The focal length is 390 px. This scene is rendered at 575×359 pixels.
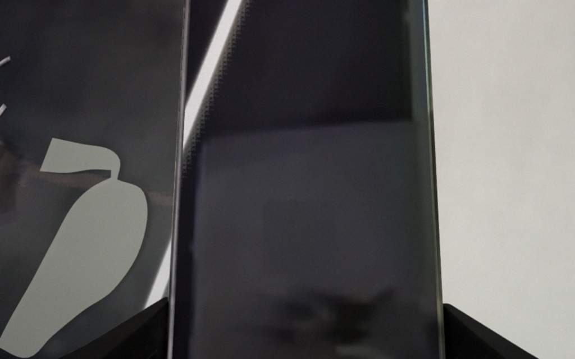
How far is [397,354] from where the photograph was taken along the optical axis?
10.1 centimetres

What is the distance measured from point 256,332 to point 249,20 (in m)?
0.09

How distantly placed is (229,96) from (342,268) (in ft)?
0.19

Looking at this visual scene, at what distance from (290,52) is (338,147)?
3.2 centimetres

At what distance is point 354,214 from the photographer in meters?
0.11

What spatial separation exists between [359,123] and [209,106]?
0.04 m

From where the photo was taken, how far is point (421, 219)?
0.349 ft

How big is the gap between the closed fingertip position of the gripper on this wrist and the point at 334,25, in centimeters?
8.7

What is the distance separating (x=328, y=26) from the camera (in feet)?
0.38

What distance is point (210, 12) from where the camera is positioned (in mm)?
117

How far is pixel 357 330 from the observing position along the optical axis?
0.10m

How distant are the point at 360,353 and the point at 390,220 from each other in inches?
1.42

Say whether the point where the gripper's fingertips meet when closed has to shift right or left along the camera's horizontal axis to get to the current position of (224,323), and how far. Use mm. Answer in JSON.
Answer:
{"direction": "left", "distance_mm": 22}

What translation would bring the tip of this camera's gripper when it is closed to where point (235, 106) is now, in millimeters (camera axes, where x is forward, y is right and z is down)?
(0, -20, -62)

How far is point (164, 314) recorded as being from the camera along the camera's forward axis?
10.3cm

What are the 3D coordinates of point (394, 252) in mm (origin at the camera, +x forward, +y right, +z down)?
(105, 29, 20)

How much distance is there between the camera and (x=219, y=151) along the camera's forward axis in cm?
11.1

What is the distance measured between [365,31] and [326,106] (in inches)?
1.03

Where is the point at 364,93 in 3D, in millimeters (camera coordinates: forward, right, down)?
(112, 22, -25)

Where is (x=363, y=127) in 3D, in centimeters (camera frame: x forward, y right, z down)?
(11.1, 2.2, -1.5)

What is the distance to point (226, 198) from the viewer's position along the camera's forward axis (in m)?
0.11
